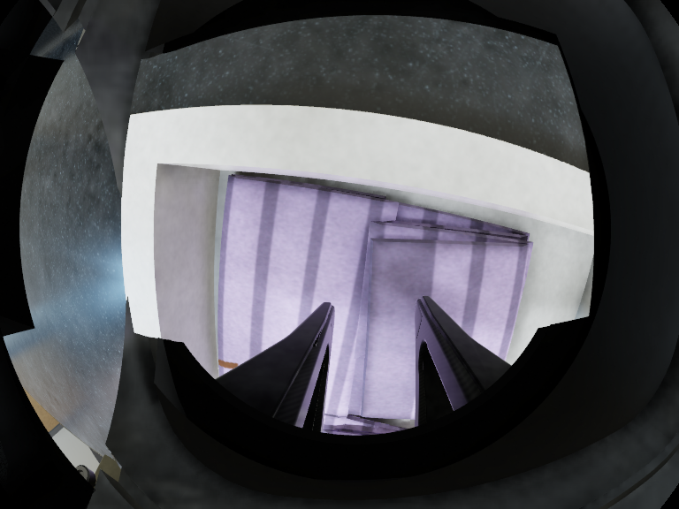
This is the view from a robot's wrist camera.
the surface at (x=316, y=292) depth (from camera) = 14.4 centimeters.
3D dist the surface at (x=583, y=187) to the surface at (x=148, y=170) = 17.1 centimeters.
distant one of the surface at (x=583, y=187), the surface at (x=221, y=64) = The surface at (x=221, y=64).
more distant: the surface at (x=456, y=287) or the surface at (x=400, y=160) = The surface at (x=456, y=287).
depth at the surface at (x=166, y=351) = 1.4 centimeters.
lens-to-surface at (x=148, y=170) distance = 9.2 centimeters.
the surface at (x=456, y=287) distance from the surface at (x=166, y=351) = 13.2 centimeters.
